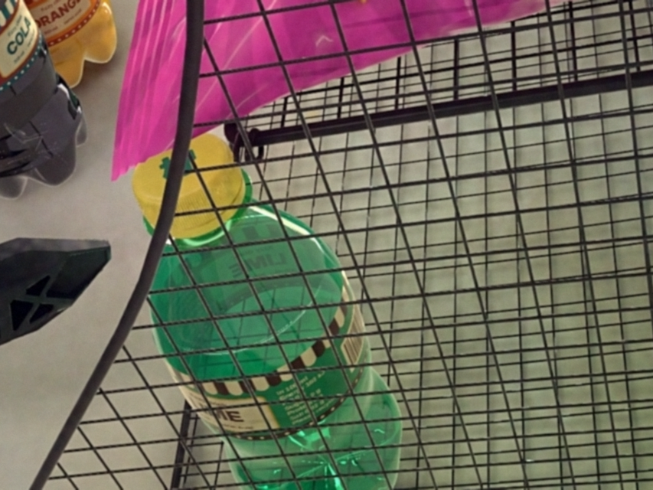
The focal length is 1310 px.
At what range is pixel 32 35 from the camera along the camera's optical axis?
57.8 cm

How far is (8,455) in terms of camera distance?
51.9 cm

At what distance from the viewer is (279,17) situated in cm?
26.7

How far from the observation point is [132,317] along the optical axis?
0.311 meters

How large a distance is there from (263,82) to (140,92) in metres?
0.036

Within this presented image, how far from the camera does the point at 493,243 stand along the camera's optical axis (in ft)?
1.719

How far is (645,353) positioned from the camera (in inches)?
18.49

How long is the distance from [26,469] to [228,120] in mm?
291

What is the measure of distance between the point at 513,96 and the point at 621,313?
23.1 centimetres

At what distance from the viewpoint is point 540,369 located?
0.477 m

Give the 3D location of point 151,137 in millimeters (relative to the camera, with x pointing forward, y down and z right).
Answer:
(276, -23, -37)

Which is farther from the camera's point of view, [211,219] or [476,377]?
[476,377]

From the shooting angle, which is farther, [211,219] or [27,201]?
[27,201]

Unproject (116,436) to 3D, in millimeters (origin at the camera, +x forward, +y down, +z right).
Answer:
(510, 74, -81)

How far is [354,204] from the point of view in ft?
1.837

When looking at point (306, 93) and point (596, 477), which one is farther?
point (596, 477)

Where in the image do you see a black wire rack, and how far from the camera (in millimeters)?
(635, 80), 265 millimeters

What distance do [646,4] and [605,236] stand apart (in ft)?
0.458
